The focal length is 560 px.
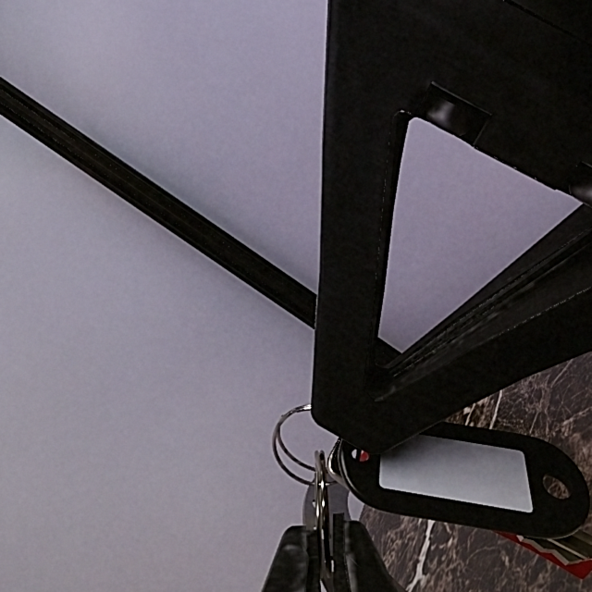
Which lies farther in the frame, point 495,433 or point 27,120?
point 27,120

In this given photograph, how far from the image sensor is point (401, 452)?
0.11 m

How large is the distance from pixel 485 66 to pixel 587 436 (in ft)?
1.07

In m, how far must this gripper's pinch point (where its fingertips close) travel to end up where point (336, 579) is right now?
0.02

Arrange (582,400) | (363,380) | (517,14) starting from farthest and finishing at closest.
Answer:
(582,400), (363,380), (517,14)

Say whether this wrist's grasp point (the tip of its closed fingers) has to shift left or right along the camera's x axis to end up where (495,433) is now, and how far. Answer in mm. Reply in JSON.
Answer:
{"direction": "right", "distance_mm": 37}

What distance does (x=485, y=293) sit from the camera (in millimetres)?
105

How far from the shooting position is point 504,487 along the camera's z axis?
0.359 ft

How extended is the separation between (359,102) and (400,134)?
0.058 feet

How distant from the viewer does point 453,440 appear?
4.57 inches

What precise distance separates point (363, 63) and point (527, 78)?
0.02 m

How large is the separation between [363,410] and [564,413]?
12.42 inches

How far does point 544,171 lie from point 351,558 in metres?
0.06

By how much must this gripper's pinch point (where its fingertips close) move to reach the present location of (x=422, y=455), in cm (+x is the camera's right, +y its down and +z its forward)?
(2.0, -1.2, 1.5)

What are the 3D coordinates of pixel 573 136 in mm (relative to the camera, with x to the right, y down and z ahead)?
(33, -19, 66)

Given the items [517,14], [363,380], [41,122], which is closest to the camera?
[517,14]

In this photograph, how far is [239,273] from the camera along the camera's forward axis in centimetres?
76.1

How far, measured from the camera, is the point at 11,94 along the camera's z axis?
75.4 centimetres

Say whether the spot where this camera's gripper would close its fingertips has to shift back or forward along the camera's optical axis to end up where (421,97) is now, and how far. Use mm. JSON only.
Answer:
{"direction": "back", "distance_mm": 28}

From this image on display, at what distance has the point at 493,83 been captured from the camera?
66 millimetres

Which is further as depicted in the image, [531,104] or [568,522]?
[568,522]

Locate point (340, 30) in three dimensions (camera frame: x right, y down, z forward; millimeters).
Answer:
(6, -33, 69)

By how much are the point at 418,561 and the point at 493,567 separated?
3.71 inches

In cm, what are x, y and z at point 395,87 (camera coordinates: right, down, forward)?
(1.3, -2.6, 7.1)

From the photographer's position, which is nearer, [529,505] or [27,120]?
[529,505]

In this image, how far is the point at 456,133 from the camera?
7.2cm

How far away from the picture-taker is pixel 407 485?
108 mm
